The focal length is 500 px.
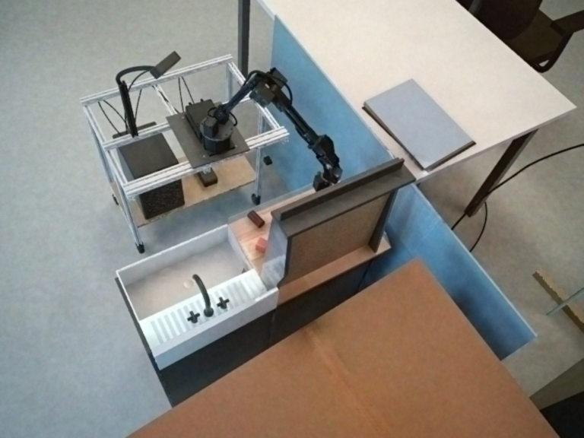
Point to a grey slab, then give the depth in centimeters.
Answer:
(430,138), 150.6 centimeters

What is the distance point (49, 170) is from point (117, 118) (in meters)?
0.403

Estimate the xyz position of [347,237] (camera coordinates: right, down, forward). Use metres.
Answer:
(0.150, 0.051, 1.357)

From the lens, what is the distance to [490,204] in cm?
230.9

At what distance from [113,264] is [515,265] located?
166.7 centimetres

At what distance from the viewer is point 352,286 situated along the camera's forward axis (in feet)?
5.339

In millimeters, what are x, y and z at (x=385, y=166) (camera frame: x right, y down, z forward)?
(214, -121, 1142)

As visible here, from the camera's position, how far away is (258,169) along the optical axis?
6.420ft

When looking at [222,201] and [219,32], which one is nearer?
[222,201]

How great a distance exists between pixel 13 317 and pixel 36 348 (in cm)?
15.8

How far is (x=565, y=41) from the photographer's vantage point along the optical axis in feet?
6.685

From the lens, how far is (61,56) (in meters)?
2.559

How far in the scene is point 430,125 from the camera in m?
1.536

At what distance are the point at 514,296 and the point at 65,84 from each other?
7.511 ft

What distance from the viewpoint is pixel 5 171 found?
7.047 feet

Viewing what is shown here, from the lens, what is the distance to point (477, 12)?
6.934ft

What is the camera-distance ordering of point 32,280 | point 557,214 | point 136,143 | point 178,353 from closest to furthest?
1. point 178,353
2. point 136,143
3. point 32,280
4. point 557,214

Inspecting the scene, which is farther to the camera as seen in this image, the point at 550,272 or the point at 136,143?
the point at 550,272
